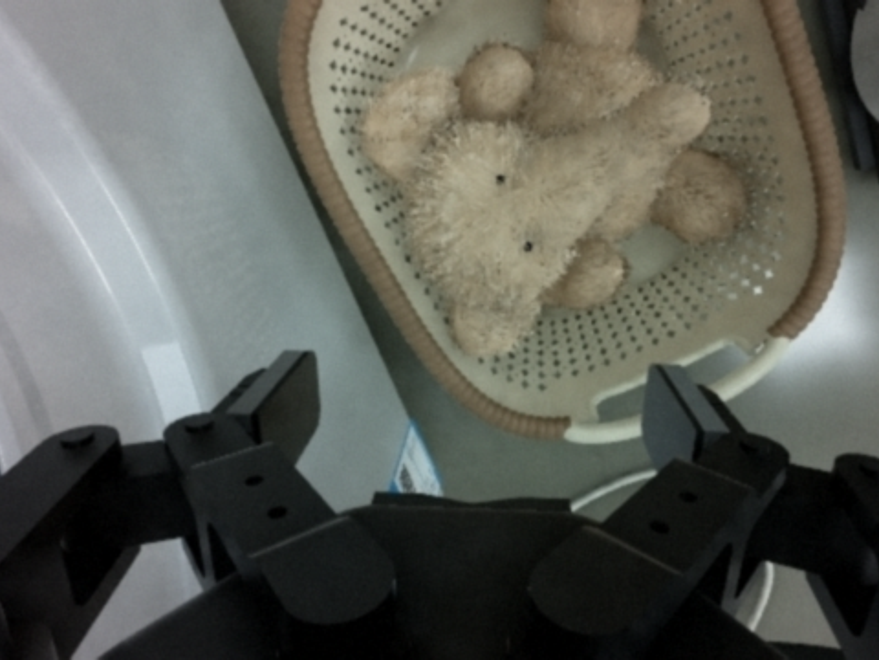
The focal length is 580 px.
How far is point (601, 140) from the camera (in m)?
0.287
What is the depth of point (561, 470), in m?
0.536
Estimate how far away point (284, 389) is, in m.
0.127
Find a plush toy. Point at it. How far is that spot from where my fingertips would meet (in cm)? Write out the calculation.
Where the fingertips would meet: pixel (482, 381), depth ~ 15.7 cm
Plush toy: pixel (469, 147), depth ~ 30.7 cm
Forward = object depth - fingertip depth = 30.7 - 15.7 = 15.0 cm
Right of the fingertips ~ -0.8 cm
Down from the fingertips ~ -11.0 cm
Total distance = sqrt(forward**2 + right**2 + down**2) = sqrt(15.0**2 + (-0.8)**2 + (-11.0)**2) = 18.6 cm
